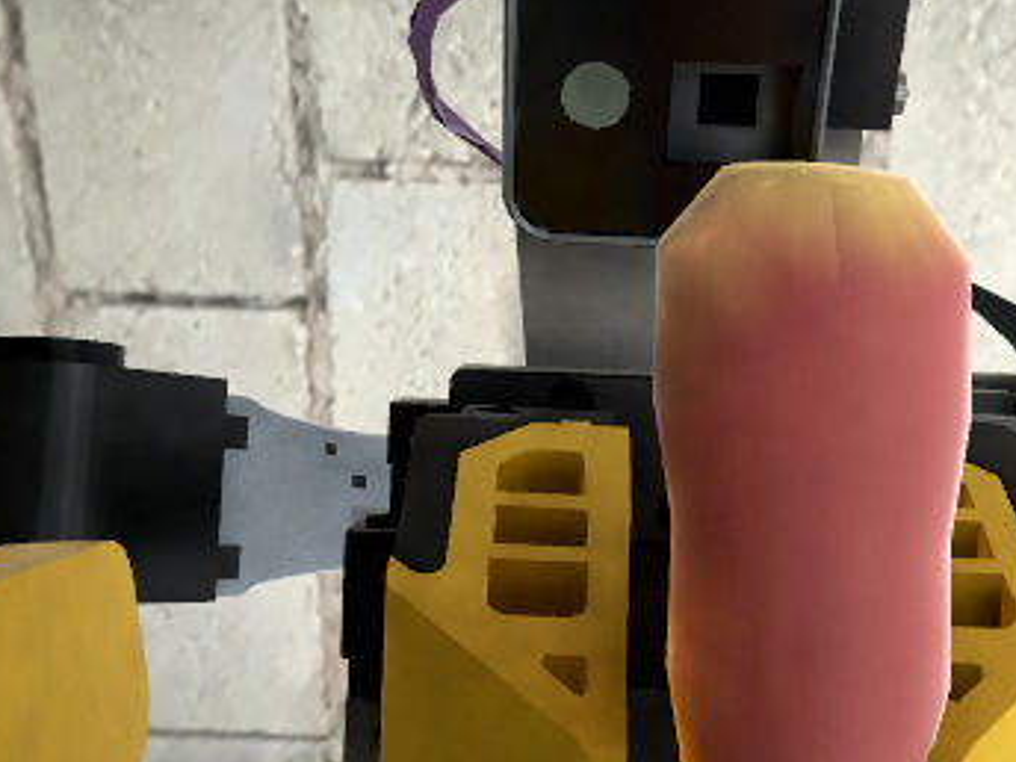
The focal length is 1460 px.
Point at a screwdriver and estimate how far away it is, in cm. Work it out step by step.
Location: (822, 453)
Edges: (670, 571), (951, 571)
Apparent span = 951 - 670 = 281 px
Physical span ~ 2.4 cm
Depth = focal length * physical span / apparent span = 1460 * 2.4 / 281 = 12.5 cm
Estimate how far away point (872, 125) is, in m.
0.202
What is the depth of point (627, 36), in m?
0.182
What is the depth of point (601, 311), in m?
0.222
